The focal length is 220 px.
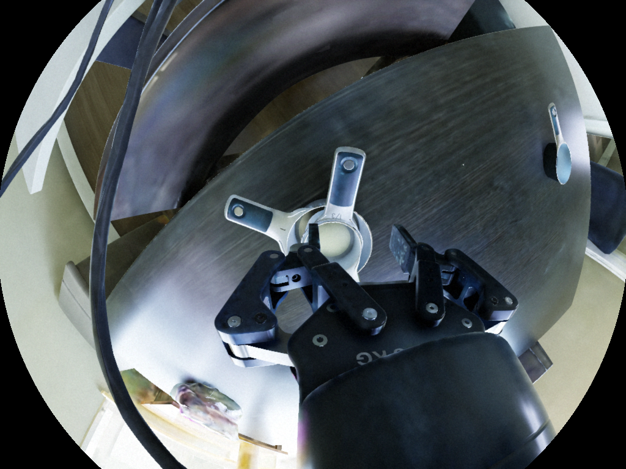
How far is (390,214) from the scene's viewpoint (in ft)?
0.814

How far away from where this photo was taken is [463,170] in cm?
22.4

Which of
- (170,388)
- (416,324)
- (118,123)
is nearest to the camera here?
(118,123)

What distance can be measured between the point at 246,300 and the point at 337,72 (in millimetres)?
1034

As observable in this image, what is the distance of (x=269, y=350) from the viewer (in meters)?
0.071

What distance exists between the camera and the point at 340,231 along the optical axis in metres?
0.233

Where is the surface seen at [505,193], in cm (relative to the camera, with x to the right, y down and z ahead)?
(28.7, -6.2, 23.1)

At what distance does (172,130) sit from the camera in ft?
0.530

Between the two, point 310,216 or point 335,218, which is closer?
point 335,218

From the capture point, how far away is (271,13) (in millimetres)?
108

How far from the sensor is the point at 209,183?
0.235m

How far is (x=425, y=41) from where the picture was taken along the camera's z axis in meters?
0.175

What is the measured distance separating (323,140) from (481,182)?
0.220 m

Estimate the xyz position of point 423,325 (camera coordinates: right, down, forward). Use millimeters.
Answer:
(41, 34, 70)

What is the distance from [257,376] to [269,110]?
0.981 metres

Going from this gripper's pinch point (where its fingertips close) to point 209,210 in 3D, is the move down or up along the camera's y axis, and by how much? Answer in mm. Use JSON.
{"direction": "up", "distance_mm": 28}

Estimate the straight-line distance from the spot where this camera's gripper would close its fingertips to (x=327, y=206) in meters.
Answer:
0.042

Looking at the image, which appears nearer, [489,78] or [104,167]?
[104,167]

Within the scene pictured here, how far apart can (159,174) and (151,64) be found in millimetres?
120

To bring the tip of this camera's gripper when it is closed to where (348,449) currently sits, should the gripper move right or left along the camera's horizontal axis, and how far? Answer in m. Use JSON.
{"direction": "left", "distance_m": 0.026}

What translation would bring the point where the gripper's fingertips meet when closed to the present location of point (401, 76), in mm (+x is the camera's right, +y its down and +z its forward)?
(67, -177, 15)

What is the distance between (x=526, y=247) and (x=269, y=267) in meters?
0.450

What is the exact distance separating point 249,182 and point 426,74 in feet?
0.811

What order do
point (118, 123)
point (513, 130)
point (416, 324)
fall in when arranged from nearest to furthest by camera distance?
point (118, 123)
point (416, 324)
point (513, 130)

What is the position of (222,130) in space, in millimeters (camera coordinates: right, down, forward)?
(-110, -127, 230)

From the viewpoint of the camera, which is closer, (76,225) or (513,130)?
(513,130)

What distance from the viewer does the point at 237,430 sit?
38.9 cm
